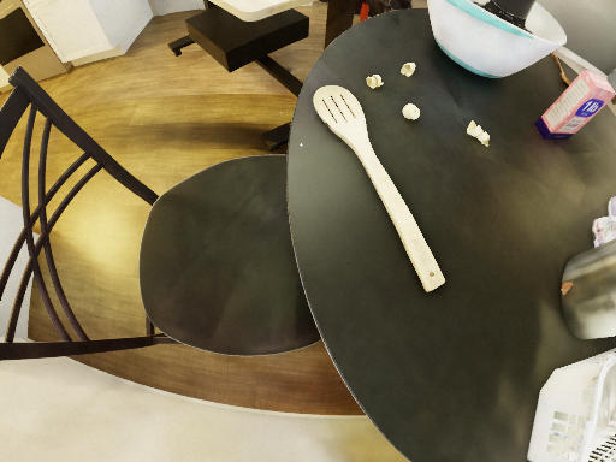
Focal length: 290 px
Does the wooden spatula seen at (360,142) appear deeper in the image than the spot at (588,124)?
no

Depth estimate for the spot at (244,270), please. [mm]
~577 millimetres

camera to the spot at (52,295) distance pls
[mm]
~976 millimetres

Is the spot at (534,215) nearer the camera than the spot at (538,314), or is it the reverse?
the spot at (538,314)

